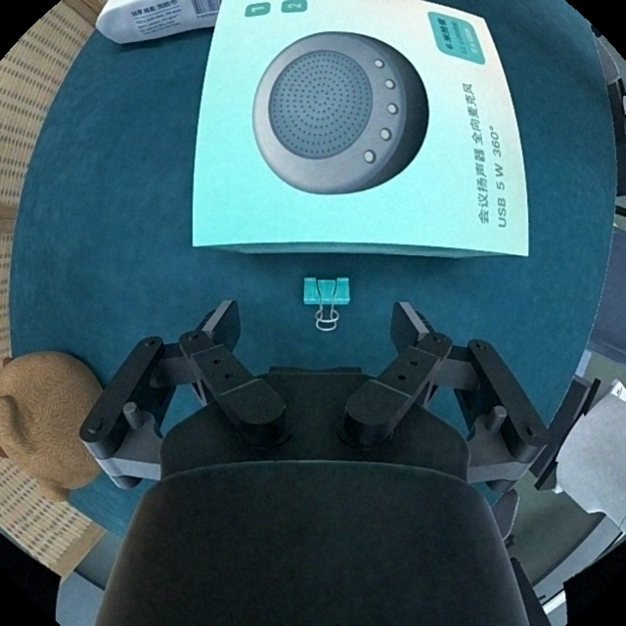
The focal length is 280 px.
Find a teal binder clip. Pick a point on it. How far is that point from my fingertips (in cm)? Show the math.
Where the fingertips would meet: pixel (315, 312), depth: about 15.6 cm
Teal binder clip: pixel (312, 292), depth: about 19.2 cm
Forward = object depth - fingertip depth = 19.2 - 15.6 = 3.6 cm
Right of the fingertips: about -0.2 cm
Down from the fingertips: about -1.4 cm
Total distance = sqrt(forward^2 + right^2 + down^2) = sqrt(3.6^2 + (-0.2)^2 + (-1.4)^2) = 3.9 cm
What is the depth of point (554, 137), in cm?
16.4
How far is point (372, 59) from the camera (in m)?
0.094
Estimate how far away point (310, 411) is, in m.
0.072
